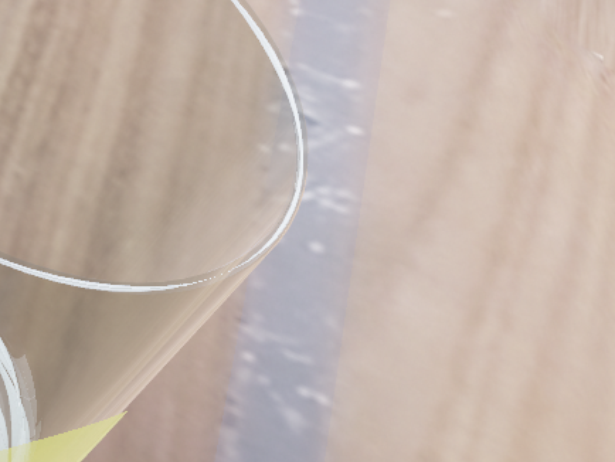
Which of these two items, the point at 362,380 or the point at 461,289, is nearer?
the point at 362,380

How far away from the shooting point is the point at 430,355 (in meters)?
0.466

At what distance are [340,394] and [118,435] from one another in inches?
1.96

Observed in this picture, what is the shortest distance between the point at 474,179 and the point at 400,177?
0.062ft

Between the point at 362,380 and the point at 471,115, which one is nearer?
the point at 362,380

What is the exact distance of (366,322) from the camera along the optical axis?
46.3cm

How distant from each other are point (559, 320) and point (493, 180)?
0.035 metres

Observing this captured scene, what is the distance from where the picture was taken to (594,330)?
49.4 cm

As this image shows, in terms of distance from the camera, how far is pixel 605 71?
554 millimetres

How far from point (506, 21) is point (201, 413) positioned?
15.5cm

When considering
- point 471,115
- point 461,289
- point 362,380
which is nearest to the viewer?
point 362,380

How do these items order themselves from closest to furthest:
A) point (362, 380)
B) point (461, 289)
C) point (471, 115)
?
point (362, 380), point (461, 289), point (471, 115)

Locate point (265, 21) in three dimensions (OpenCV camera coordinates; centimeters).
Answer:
(-0.8, -4.2, 50.6)

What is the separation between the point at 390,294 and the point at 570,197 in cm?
6.3

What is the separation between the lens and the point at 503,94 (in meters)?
0.530

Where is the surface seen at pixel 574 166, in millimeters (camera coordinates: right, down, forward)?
(56, -13, 526)

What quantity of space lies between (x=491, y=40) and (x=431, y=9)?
15 millimetres

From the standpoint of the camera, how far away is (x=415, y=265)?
1.577ft

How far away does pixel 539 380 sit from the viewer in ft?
1.564

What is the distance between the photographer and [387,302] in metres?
0.470

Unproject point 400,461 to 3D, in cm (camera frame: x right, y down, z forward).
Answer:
(1.6, 4.1, 44.4)

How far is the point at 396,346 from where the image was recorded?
0.463 metres
